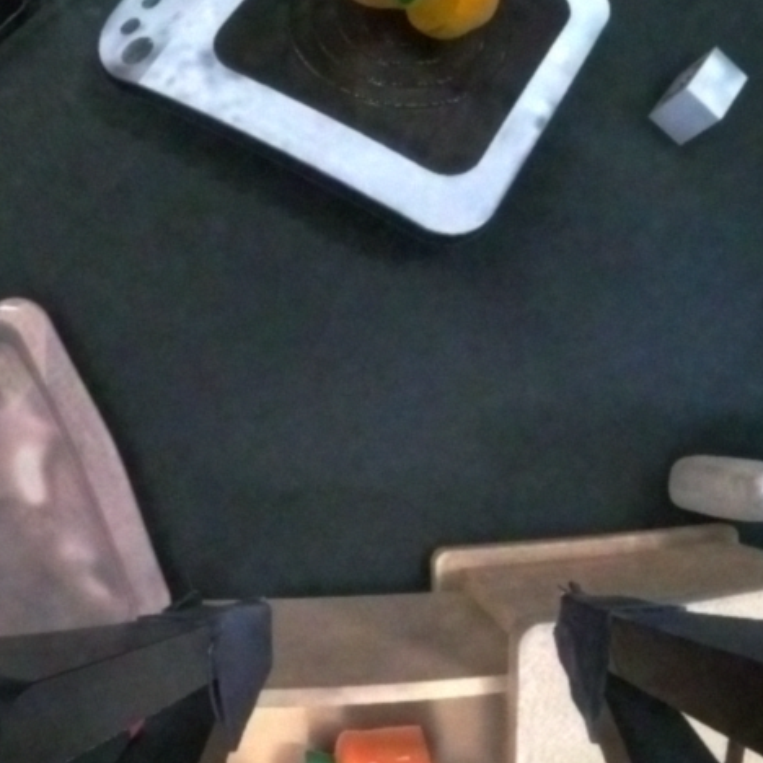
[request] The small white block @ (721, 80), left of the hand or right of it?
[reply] Right
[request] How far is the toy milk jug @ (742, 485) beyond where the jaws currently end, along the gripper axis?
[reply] 11.0 cm
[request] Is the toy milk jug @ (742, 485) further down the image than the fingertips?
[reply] No
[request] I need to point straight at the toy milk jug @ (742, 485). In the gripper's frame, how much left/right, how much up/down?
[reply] Right: 12.5 cm, down: 1.0 cm
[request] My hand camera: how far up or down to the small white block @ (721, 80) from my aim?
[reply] Up: 16.4 cm
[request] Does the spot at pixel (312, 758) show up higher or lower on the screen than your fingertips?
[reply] Lower
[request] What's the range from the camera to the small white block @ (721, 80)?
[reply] 23.0 cm
